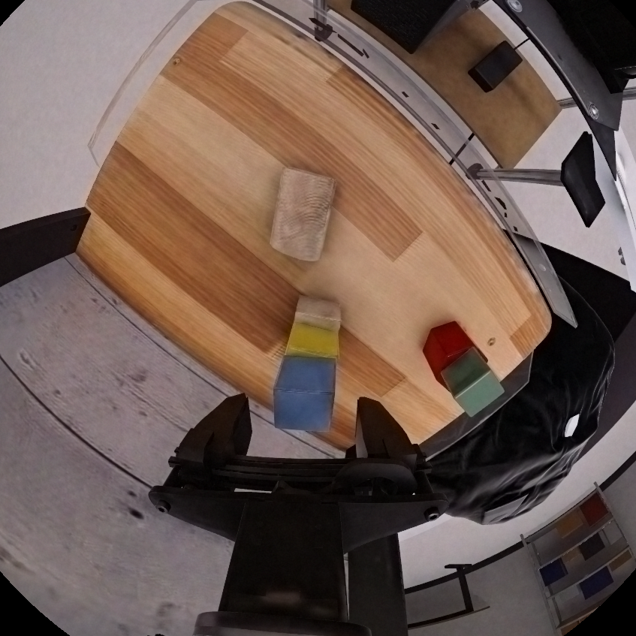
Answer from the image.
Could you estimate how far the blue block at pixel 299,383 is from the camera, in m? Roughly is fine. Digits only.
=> 0.13
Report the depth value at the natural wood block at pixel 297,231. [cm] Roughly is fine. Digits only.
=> 16
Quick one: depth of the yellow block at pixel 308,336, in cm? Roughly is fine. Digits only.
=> 17
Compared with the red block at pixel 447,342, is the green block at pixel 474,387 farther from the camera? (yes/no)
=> No
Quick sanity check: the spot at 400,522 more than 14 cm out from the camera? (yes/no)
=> No
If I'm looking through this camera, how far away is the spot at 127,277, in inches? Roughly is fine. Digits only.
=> 8
